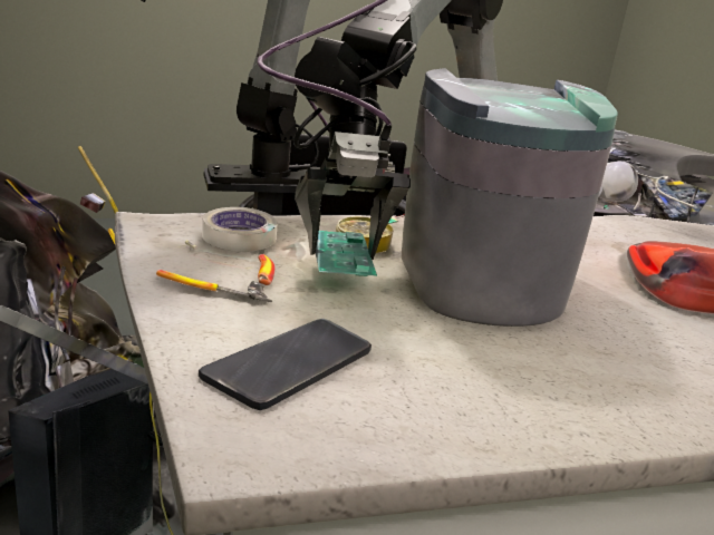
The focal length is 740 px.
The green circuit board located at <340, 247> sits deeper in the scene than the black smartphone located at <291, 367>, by 20.8 cm.
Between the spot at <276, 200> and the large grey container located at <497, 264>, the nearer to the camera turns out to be the large grey container located at <497, 264>.
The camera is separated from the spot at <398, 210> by 199.8 cm.
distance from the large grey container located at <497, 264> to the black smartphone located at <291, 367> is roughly 26.7 cm
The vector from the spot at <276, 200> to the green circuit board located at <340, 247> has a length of 33.9 cm.
